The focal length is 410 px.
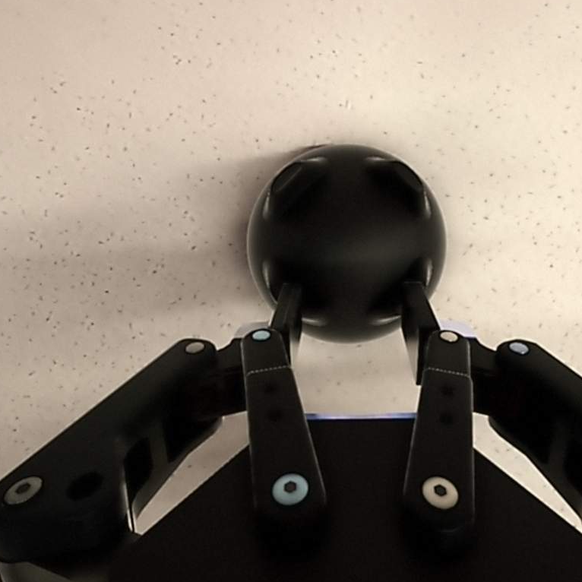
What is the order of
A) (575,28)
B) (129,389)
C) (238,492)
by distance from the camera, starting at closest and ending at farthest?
(238,492), (129,389), (575,28)

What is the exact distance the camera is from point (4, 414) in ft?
0.96

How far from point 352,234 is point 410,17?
0.538 feet

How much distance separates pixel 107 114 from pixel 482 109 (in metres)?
0.24

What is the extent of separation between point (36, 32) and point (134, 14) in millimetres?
65

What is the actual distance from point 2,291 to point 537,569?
310 mm

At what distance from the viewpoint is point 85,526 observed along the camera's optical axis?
0.09 metres

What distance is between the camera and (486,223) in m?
0.24

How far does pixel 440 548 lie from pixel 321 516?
1.9 centimetres

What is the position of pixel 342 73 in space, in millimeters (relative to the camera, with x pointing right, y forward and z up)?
(34, 246, 143)

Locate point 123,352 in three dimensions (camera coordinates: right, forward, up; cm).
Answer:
(-9.9, 27.9, -3.3)

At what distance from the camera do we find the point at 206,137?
0.26m

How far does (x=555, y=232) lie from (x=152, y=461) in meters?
0.25

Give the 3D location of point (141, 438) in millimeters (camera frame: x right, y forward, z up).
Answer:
(-33, 109, -32)

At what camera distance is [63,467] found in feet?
0.30

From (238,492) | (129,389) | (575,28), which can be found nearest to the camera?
(238,492)

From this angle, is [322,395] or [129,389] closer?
[129,389]

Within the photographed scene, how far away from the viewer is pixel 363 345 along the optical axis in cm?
25.9

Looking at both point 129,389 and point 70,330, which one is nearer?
point 129,389

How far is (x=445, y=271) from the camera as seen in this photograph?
0.814 feet

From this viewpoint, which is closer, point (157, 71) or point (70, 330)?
point (157, 71)

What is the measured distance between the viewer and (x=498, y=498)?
0.08m

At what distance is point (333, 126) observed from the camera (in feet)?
0.82
